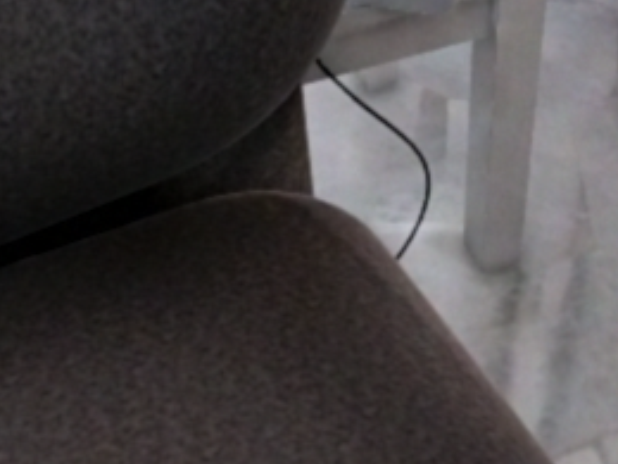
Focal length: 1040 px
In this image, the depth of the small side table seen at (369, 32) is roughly 71.5 centimetres.
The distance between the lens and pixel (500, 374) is 86.2 centimetres.
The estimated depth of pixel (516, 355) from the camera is 87.3 centimetres.
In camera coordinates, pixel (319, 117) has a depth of 110.3 centimetres.
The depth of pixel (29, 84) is 32.3 centimetres.
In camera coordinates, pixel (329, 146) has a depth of 107.0 centimetres.
